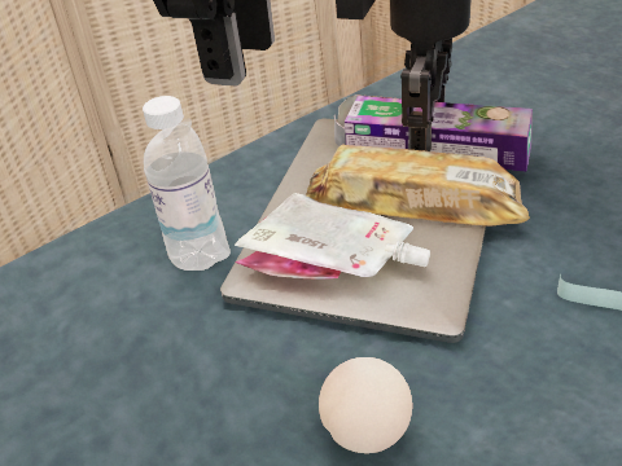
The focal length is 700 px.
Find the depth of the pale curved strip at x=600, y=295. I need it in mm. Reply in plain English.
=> Roughly 563 mm from the viewpoint.
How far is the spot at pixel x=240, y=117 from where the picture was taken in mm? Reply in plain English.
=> Around 1510 mm.
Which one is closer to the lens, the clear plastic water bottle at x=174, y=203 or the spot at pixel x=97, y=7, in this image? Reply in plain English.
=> Going with the clear plastic water bottle at x=174, y=203.
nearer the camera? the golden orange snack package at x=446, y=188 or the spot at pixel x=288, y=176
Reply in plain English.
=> That would be the golden orange snack package at x=446, y=188.
